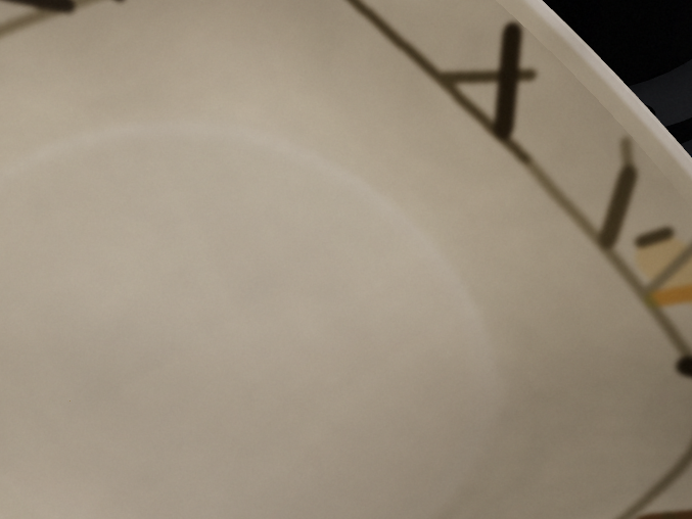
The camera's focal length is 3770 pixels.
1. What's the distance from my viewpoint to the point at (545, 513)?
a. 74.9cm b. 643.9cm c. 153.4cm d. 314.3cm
a
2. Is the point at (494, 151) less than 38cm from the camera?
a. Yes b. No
b
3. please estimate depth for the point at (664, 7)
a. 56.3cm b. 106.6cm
b
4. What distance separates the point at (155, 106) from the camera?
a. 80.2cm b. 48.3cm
a
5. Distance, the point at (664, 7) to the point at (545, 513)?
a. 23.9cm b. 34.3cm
b
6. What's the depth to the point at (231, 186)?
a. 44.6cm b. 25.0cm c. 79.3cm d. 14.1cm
c
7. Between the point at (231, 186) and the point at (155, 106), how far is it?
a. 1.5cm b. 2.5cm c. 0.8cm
b
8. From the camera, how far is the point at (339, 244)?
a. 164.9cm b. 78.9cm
b
